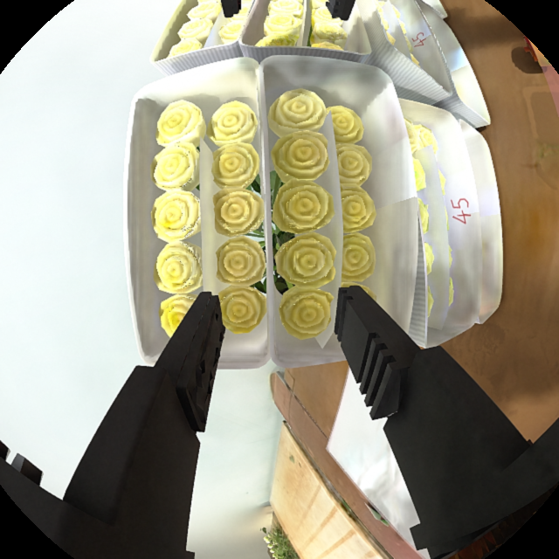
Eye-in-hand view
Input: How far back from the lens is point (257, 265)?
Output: ~7 inches.
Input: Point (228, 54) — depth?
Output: ~5 inches.
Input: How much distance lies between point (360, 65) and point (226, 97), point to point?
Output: ~4 inches.
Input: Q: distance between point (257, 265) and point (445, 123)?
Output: ~9 inches.
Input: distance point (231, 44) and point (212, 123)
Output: ~3 inches.
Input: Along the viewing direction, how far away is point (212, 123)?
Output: ~6 inches.
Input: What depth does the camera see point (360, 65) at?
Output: ~4 inches.
